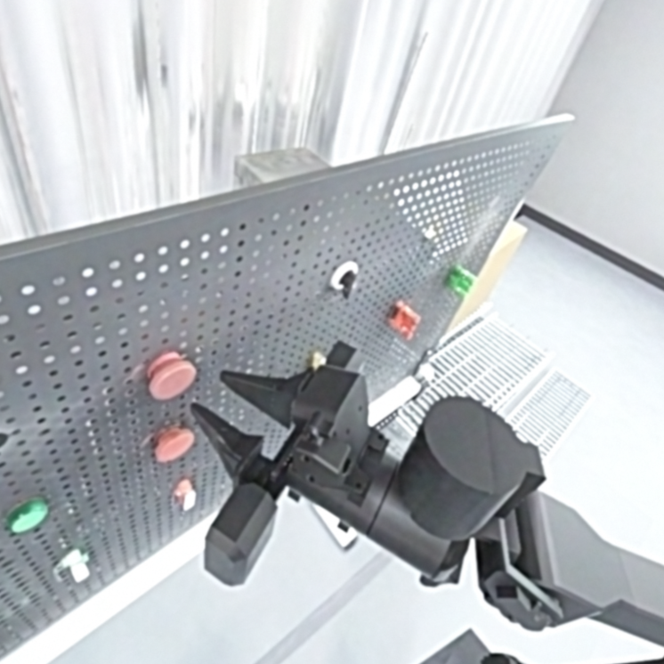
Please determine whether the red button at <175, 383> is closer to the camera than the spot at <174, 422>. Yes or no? Yes.
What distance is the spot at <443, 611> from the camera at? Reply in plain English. The spot at <443, 611> has a depth from the camera of 154.5 cm.
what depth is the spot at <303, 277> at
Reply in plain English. Along the camera's viewing axis, the spot at <303, 277> is 42.7 cm out.
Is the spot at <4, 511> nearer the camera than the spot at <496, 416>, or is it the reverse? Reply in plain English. Measured from the camera, the closer of the spot at <4, 511> and the spot at <496, 416> is the spot at <496, 416>.
